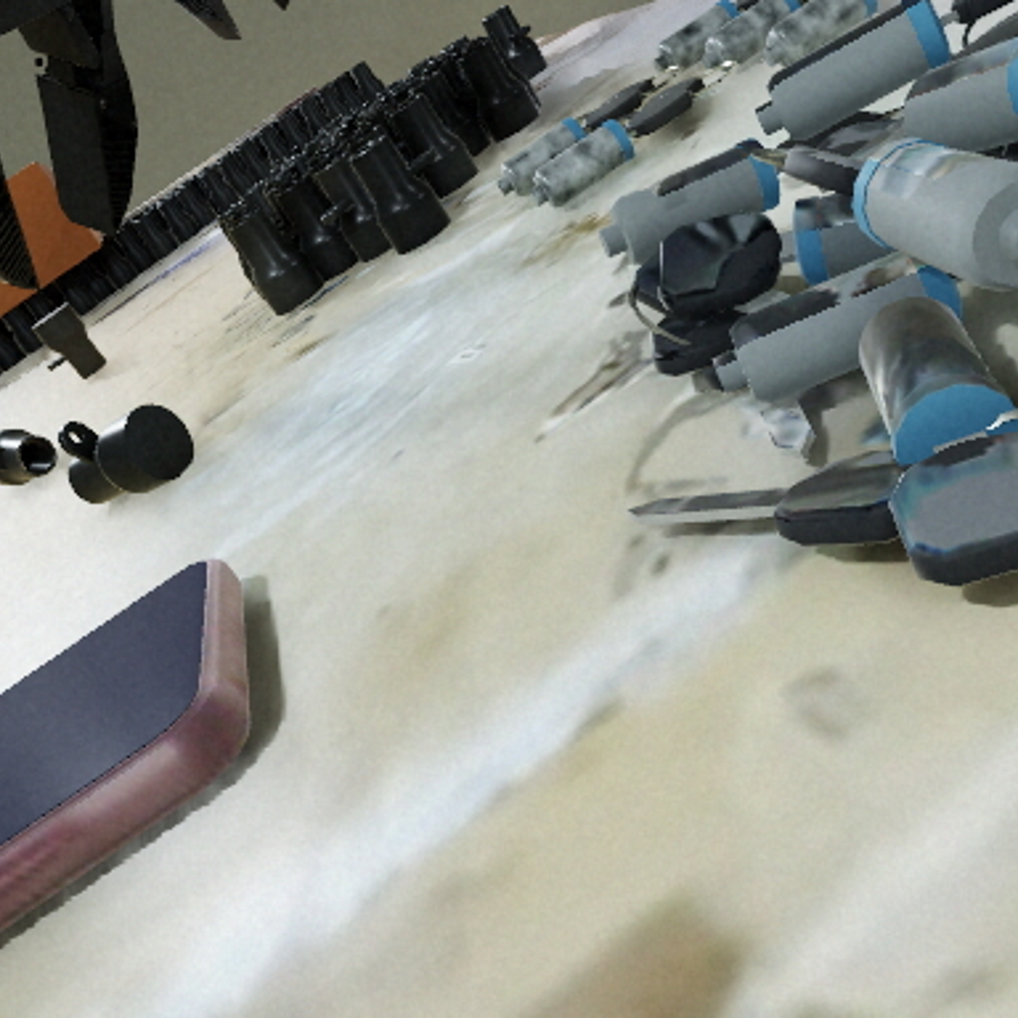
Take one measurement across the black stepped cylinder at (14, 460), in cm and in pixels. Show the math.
Physical span ≈ 2.5 cm
Endpoints: (14, 429), (14, 485)
Span in pixels = 485 − 429 = 56 px
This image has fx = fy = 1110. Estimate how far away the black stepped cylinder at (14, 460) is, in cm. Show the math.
Distance from the camera = focal length × physical span ÷ span in pixels = 1110 × 2.5 ÷ 56 = 49.6 cm
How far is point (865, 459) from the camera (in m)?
0.143
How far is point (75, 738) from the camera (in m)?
0.196
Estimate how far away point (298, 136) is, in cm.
113.8
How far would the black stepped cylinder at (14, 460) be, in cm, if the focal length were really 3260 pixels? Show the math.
Distance from the camera = focal length × physical span ÷ span in pixels = 3260 × 2.5 ÷ 56 = 145.5 cm
